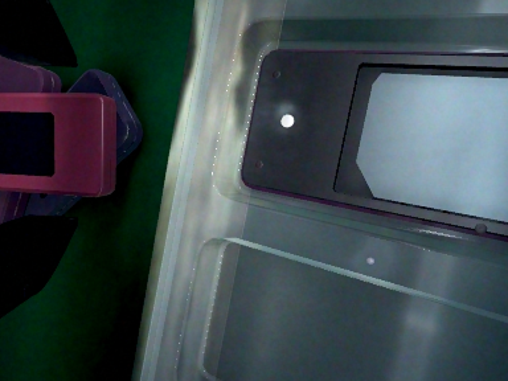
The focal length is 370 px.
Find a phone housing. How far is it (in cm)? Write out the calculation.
Pixel: (435, 125)
Opposite edges: (390, 217), (393, 51)
Apparent size = √((393 - 390)² + (217 - 51)²) = 166 px
Actual size ≈ 5.4 cm
Depth = focal length · actual size / apparent size = 370 · 5.4 / 166 = 12.0 cm
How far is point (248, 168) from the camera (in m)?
0.14
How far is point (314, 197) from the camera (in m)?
0.13
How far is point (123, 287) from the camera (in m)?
0.22
